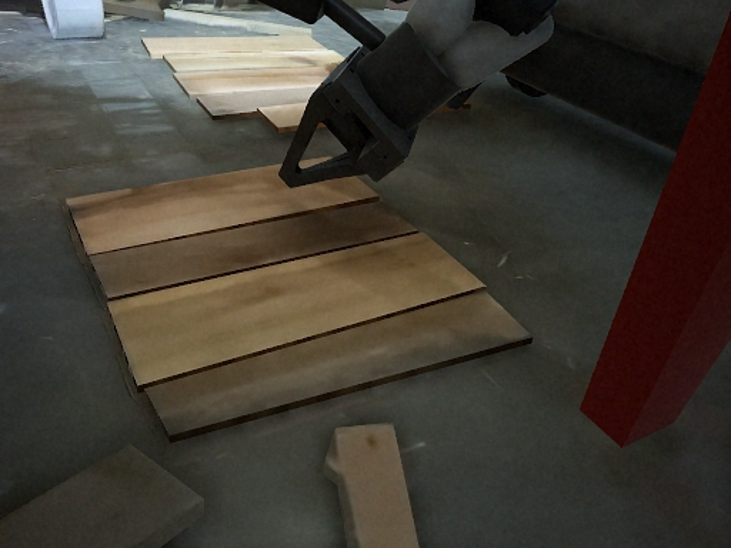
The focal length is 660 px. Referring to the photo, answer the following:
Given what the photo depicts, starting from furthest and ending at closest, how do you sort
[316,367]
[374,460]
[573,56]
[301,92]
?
1. [301,92]
2. [573,56]
3. [316,367]
4. [374,460]

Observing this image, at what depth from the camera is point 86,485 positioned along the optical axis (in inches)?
9.78

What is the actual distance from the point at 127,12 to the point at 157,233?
57.8 centimetres

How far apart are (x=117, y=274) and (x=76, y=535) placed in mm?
201

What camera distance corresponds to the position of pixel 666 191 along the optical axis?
0.873 ft

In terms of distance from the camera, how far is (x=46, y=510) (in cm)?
23.4

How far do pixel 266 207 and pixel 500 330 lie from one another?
0.198 m

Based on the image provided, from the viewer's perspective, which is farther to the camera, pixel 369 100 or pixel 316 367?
pixel 369 100

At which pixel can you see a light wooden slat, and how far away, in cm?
[210, 80], 71.1 cm

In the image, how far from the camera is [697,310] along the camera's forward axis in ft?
0.890

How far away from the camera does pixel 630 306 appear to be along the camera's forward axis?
0.979ft

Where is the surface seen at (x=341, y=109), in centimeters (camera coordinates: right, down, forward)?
(-1.4, -10.0, 40.3)

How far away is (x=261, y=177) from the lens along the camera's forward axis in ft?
1.730

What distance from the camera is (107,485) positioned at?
250 millimetres

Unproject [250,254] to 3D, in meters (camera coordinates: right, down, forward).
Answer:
(-0.075, -0.013, 0.431)

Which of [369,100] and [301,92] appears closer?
[369,100]

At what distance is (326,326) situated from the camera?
377 mm
